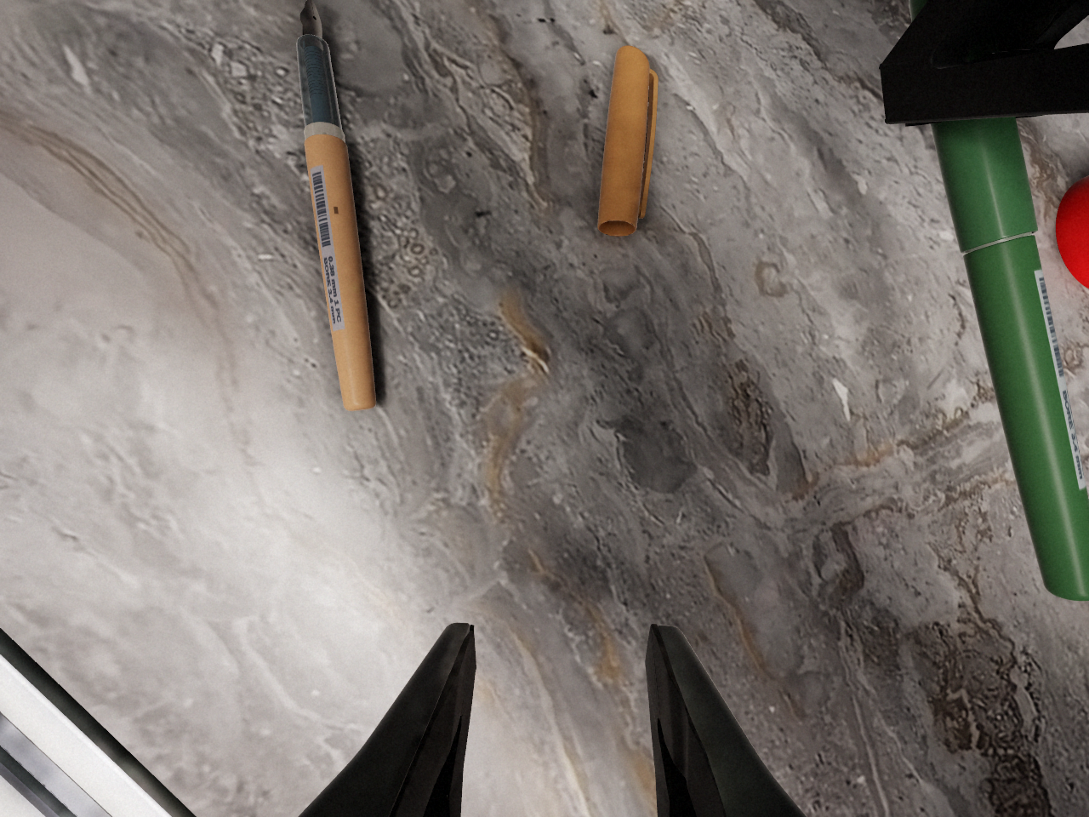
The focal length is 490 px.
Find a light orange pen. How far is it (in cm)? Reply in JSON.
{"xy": [339, 296], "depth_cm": 13.9}
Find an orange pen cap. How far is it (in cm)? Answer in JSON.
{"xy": [627, 103], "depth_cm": 15.4}
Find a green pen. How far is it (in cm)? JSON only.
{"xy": [1063, 536], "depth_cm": 10.4}
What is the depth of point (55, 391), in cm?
13.7
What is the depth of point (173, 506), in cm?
14.0
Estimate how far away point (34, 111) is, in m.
0.14
